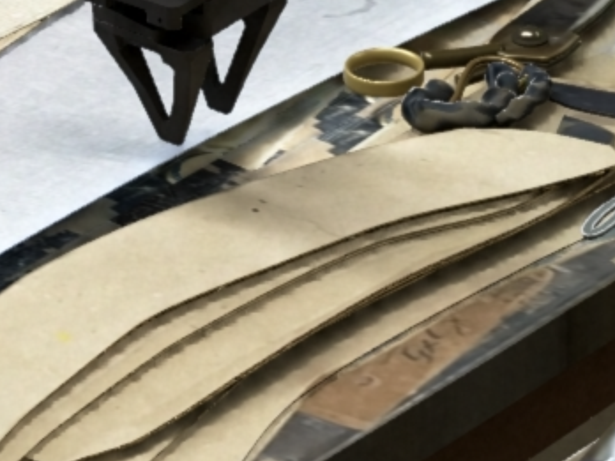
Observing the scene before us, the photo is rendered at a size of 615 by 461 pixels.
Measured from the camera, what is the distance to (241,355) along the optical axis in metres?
2.269

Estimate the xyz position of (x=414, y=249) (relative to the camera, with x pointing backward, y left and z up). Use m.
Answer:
(-2.362, -0.055, -0.010)

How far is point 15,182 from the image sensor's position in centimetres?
243.6

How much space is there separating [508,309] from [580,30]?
29.3 centimetres

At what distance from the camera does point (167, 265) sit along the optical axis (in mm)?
2327

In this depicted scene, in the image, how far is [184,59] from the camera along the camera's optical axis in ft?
7.649

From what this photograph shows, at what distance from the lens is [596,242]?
2.402 metres

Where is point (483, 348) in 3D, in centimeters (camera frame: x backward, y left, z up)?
(-230.7, -8.9, -6.0)

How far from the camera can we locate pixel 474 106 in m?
2.467

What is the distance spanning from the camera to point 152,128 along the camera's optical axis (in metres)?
2.486

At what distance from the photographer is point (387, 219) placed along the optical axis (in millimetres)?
2368

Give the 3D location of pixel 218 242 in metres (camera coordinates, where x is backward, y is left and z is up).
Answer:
(-2.348, 0.046, -0.006)

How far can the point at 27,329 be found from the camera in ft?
7.479
